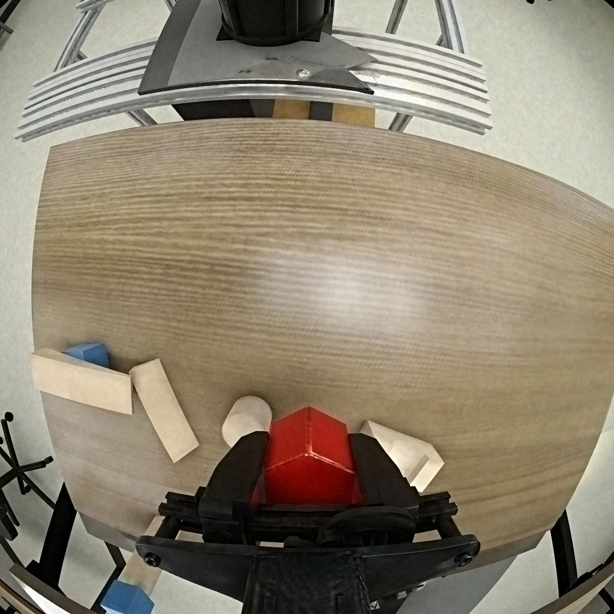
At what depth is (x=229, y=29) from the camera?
0.513 feet

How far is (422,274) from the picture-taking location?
0.190m

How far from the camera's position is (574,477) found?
0.700ft

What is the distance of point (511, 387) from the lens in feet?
0.652

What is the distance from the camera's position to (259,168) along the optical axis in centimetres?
18.3

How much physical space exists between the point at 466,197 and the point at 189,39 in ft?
0.873

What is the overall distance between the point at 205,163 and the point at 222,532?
209mm

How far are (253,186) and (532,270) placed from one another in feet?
0.731

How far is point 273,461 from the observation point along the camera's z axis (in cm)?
9.7

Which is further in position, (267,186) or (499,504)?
(499,504)

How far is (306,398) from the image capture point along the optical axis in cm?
19.9

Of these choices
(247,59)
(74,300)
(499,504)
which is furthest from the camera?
(499,504)

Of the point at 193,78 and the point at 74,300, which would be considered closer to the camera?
the point at 193,78

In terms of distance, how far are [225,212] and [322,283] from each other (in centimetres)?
8.1

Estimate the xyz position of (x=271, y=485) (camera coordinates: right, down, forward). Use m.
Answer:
(-0.013, 0.065, 0.094)

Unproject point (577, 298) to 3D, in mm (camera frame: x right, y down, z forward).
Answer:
(249, -8, 190)

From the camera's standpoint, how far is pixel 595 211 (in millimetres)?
181
